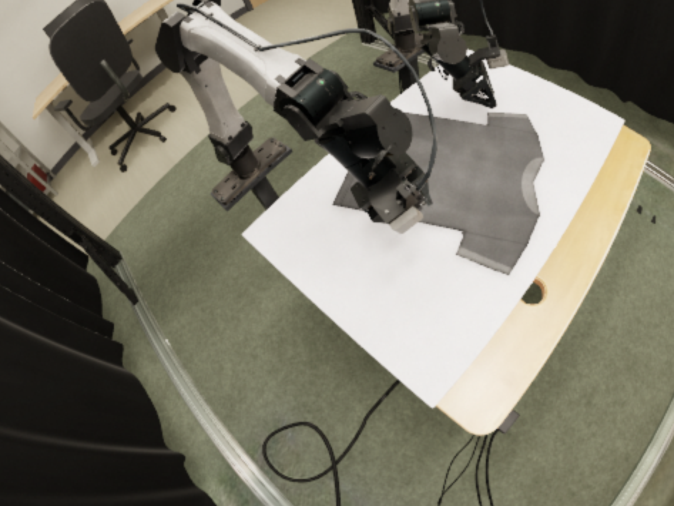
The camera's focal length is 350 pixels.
What's the camera's distance to the surface at column 523, row 20?
Options: 27.2 inches | 49.3 inches
49.3 inches

What's the distance from my viewpoint to the surface at column 358, row 245?
Options: 25.0 inches | 13.8 inches | 7.6 inches | 4.2 inches
25.0 inches

what depth is the surface at column 499, row 124 at
Options: 14.7 inches | 26.8 inches
26.8 inches

How far off is the surface at column 232, row 254 from whoever took this picture?
Options: 108.4 inches | 60.0 inches
60.0 inches

If I'm looking through this camera, how far away is the surface at column 324, row 322?
Options: 89.6 inches | 161.5 inches | 27.6 inches | 49.7 inches
49.7 inches

What distance separates the surface at column 563, row 386 from the camera?
Options: 20.0 inches | 65.4 inches | 36.2 inches | 11.1 inches
36.2 inches

For this image, determine the depth of the surface at column 480, row 422.
Options: 8.5 inches | 5.9 inches | 17.8 inches | 12.3 inches
17.8 inches

